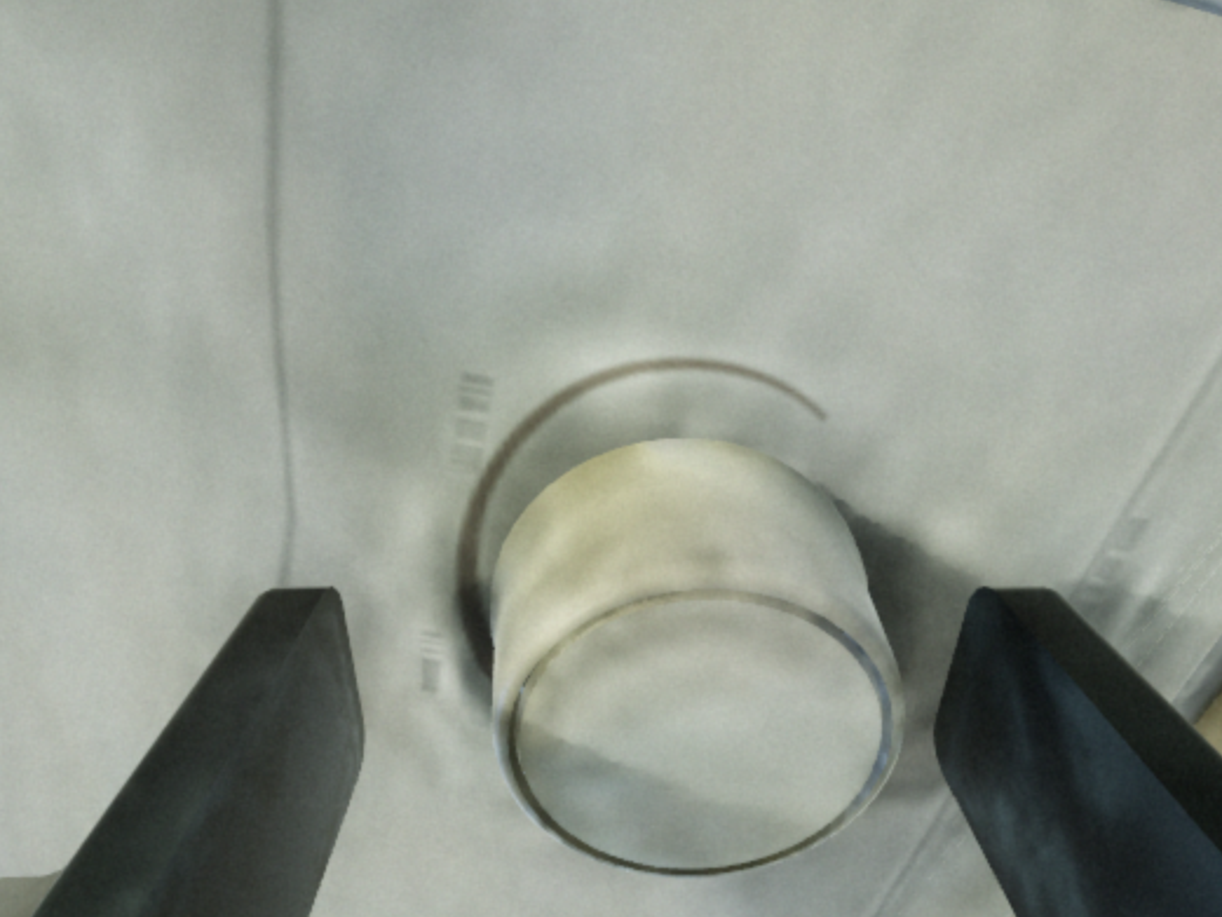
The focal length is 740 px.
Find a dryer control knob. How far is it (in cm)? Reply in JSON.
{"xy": [763, 678], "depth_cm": 5.9}
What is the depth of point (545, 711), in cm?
6.1
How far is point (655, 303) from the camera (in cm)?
6.6
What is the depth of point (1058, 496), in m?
0.07
